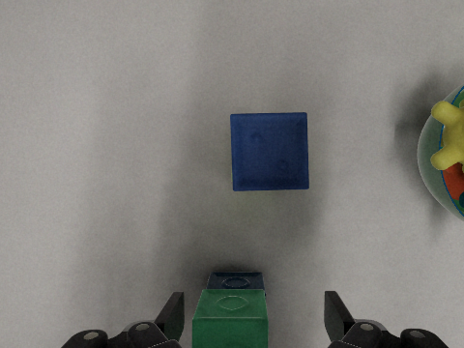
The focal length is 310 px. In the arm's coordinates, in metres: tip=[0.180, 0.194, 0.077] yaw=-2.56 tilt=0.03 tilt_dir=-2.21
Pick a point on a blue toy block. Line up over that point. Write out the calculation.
Blue toy block: pixel (284, 147)
Going straight down, the gripper lands at: (251, 242)
Offset right in the image ~ 0.022 m
Offset up in the image ~ 0.092 m
Image right, in the arm's axes = (cos(yaw), sin(yaw)) = (cos(-2.56), sin(-2.56)) = (-0.836, -0.549)
Image up, in the arm's axes = (-sin(yaw), cos(yaw)) = (0.549, -0.836)
Move = offset right * image right + offset up * image up = 0.022 * (-0.836, -0.549) + 0.092 * (0.549, -0.836) = (0.032, -0.089) m
Target = tip + move = (0.180, 0.194) + (0.032, -0.089) = (0.212, 0.105) m
Distance to move = sqrt(0.032**2 + (-0.089)**2) = 0.095 m
Lined up before moving (within 0.02 m)? 0.095 >= 0.02, so no
